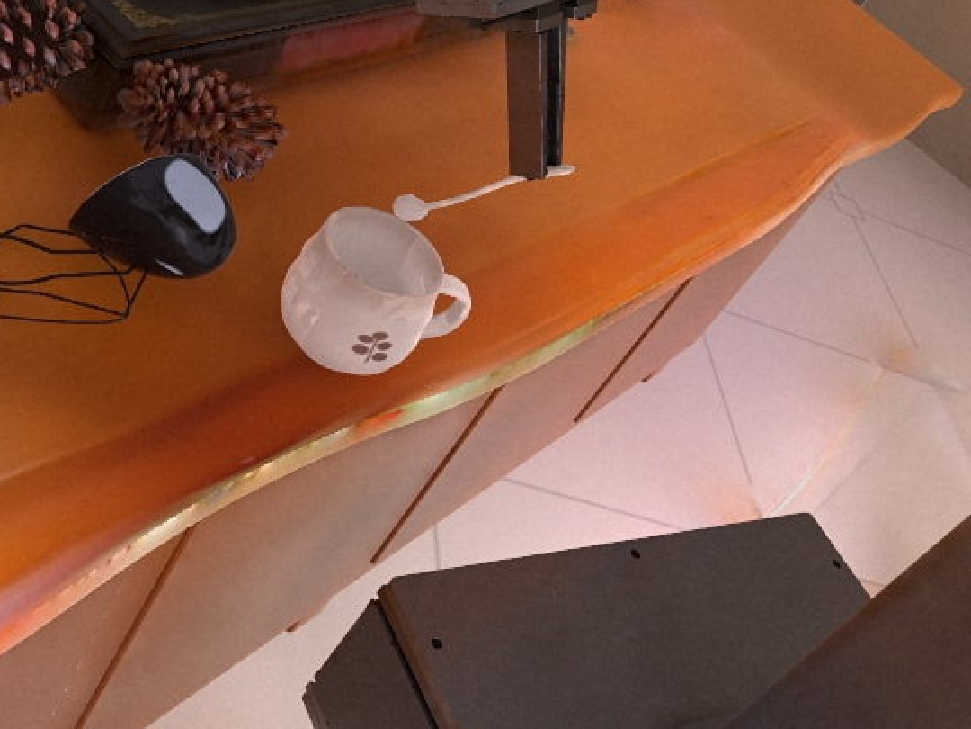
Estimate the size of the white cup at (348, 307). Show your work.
True span ≈ 10.1 cm
Edge pixels: (301, 347), (429, 242)
Apparent span = √((429 - 301)² + (347 - 242)²) = 166 px
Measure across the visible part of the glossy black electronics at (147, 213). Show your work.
True span ≈ 6.9 cm
Edge pixels: (126, 170), (181, 280)
Apparent span = √((181 - 126)² + (280 - 170)²) = 123 px
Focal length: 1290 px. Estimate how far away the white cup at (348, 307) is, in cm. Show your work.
Depth = focal length × true span / apparent span = 1290 × 10.1 / 166 = 78.5 cm
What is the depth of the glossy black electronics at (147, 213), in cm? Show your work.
Depth = focal length × true span / apparent span = 1290 × 6.9 / 123 = 72.4 cm
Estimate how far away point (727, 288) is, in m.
1.836
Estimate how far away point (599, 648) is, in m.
1.017
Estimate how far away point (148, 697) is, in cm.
107.2
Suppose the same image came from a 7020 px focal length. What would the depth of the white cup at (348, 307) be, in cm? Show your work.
Depth = focal length × true span / apparent span = 7020 × 10.1 / 166 = 427.1 cm
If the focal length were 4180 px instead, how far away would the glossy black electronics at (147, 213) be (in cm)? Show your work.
Depth = focal length × true span / apparent span = 4180 × 6.9 / 123 = 234.5 cm
